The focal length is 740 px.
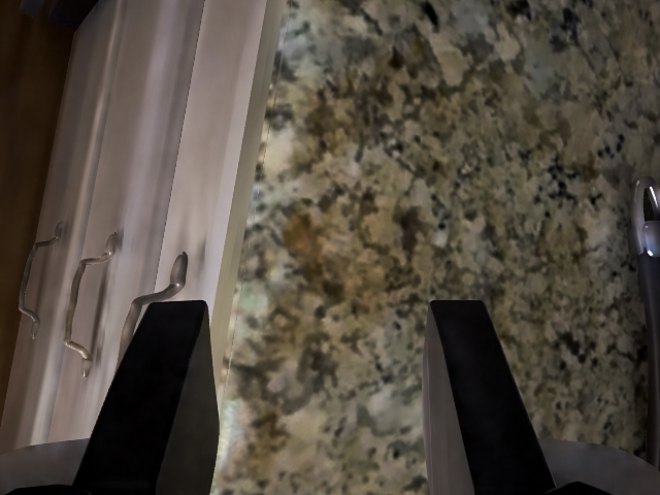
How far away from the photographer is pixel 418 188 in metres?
0.33

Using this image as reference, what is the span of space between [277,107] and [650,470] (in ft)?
0.81

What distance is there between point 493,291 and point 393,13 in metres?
0.14

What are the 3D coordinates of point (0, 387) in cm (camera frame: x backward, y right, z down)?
(-107.7, -48.1, 20.4)

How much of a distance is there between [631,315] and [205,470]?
35.5cm

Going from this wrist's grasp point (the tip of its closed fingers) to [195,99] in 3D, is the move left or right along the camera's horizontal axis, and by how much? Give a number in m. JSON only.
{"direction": "left", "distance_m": 0.080}

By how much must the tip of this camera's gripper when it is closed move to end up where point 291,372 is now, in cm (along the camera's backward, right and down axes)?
(-19.7, -1.4, 3.5)

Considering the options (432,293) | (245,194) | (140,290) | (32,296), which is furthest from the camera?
(32,296)

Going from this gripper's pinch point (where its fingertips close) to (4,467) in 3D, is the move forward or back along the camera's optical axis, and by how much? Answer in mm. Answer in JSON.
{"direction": "back", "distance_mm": 31}

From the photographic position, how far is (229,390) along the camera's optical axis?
28.9 cm

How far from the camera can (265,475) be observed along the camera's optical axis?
0.29 metres

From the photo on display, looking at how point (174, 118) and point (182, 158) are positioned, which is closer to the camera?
point (182, 158)

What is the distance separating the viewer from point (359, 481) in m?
0.32

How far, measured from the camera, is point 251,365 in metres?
0.29

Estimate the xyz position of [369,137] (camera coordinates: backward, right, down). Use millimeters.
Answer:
(-315, 17, -47)

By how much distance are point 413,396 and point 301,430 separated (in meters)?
0.06

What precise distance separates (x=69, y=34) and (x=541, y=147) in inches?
37.22

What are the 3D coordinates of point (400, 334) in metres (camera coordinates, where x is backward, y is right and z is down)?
(-0.324, 0.031, 0.038)

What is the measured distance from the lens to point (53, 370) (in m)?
0.70

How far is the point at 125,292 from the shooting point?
1.687 ft

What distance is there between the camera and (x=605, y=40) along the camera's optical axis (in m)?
0.39

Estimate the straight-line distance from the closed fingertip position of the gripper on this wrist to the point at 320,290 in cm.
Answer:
20.3

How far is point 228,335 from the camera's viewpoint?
0.29m

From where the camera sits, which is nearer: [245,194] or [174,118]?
[245,194]

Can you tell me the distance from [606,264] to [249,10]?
0.23m

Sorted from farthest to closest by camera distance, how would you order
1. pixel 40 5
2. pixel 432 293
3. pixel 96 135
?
pixel 40 5
pixel 96 135
pixel 432 293

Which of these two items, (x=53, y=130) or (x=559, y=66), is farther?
(x=53, y=130)
